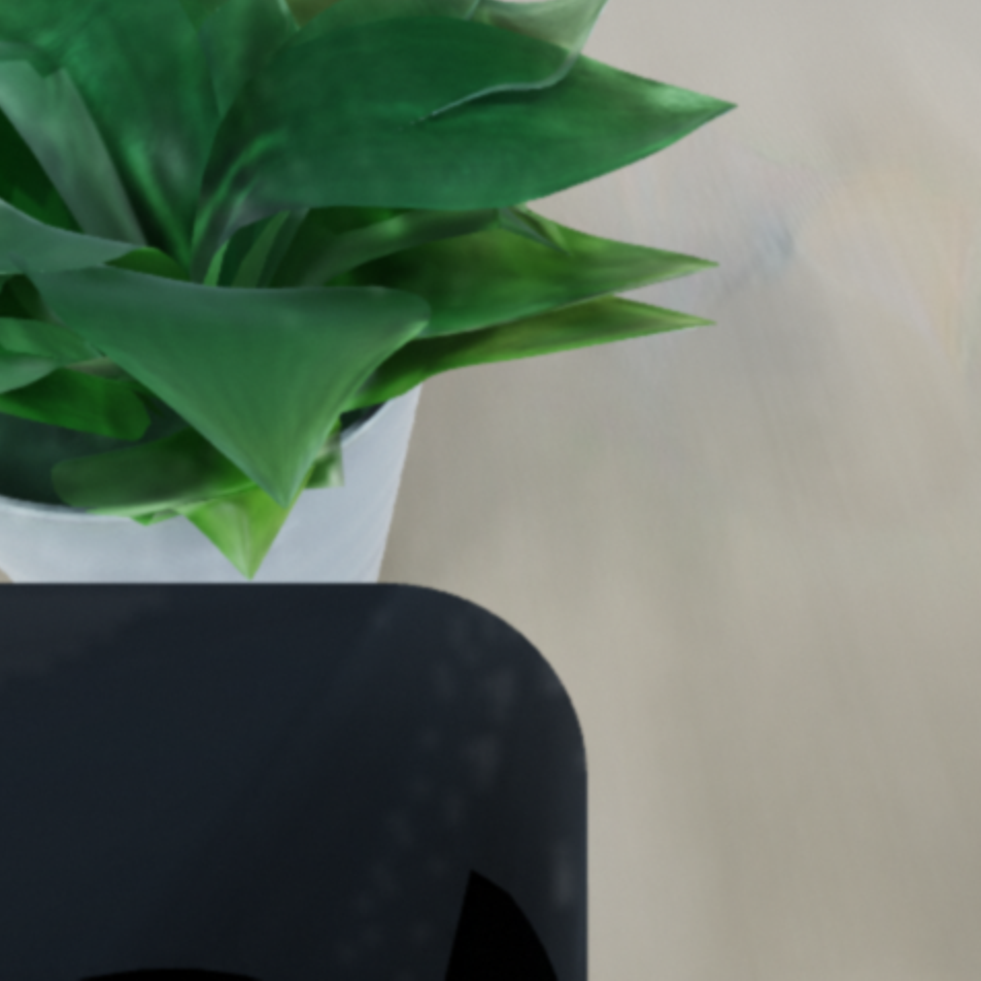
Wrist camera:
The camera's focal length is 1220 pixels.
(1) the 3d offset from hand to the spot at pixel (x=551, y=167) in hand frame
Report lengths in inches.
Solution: left 0.3 inches / up 2.5 inches / forward 4.0 inches
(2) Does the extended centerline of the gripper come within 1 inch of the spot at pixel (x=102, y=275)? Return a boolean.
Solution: false
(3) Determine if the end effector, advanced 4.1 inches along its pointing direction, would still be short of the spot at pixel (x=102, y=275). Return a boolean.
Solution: false
